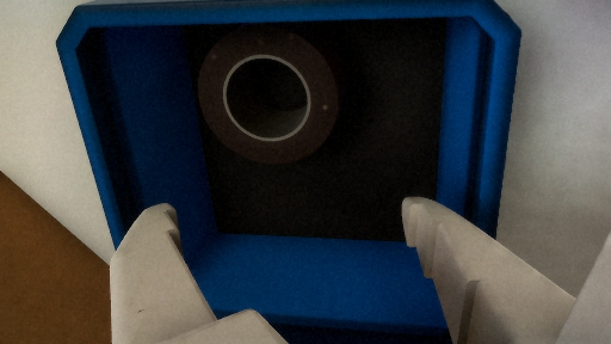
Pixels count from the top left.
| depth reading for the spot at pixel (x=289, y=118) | 17.2 centimeters |
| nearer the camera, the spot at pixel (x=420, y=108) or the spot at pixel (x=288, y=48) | the spot at pixel (x=288, y=48) |
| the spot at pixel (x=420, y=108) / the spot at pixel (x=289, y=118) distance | 4.5 centimeters |
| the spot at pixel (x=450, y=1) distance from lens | 10.6 centimeters |
